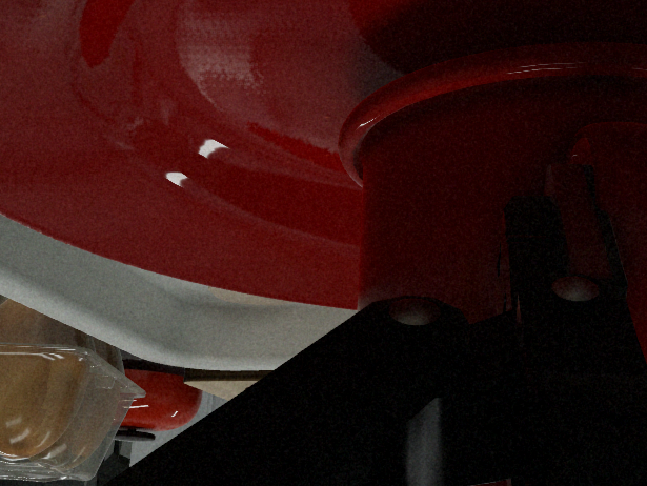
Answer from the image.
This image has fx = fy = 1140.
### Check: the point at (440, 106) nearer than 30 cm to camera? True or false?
true

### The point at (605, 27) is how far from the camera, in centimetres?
20.5 cm

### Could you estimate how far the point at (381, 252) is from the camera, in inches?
7.9 in

